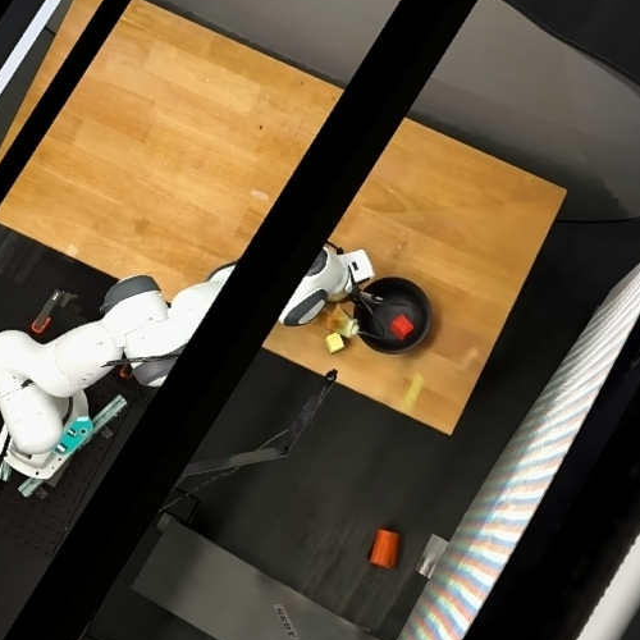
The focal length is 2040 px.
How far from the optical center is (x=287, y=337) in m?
4.512

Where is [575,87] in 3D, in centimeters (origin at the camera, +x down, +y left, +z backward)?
(-47.2, -51.9, -414.6)

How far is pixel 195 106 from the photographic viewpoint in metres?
4.603

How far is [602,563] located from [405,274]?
94.5 cm

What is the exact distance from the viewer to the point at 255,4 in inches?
175.34

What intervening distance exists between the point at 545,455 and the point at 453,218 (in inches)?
41.63

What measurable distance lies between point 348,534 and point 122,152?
120.2 centimetres

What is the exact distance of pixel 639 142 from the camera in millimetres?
4339

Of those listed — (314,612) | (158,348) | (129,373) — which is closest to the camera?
(158,348)

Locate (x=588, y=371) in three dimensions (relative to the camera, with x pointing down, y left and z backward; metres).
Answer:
(0.095, -0.490, -3.717)

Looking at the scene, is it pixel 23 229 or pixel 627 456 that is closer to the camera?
pixel 23 229

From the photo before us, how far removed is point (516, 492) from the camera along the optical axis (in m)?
3.805

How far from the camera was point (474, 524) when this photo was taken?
4417 millimetres

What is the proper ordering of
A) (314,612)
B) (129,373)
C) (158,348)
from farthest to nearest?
(314,612)
(129,373)
(158,348)

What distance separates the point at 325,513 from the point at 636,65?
4.635 ft

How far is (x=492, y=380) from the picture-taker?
17.070 feet

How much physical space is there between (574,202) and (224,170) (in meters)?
0.898

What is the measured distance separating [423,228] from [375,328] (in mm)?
247

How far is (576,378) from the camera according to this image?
401.3 cm

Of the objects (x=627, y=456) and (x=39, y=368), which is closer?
(x=39, y=368)

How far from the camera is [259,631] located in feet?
16.597

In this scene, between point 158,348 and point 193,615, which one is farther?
point 193,615

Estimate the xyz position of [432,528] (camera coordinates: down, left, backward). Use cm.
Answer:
(52.8, -28.4, -516.0)
